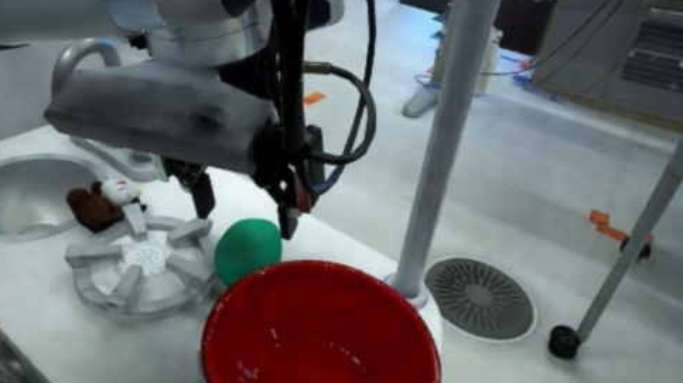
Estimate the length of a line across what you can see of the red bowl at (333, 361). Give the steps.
Real size ≈ 15.6 cm
Opposite edges: (201, 363), (441, 363)
Apparent size = 441 − 201 = 240 px
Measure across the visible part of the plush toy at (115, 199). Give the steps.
Real size ≈ 7.8 cm
Opposite edges: (73, 215), (141, 191)
Apparent size = √((141 − 73)² + (215 − 191)²) = 72 px
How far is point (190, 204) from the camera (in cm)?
59.5
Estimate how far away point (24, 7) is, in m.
0.204
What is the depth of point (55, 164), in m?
0.648
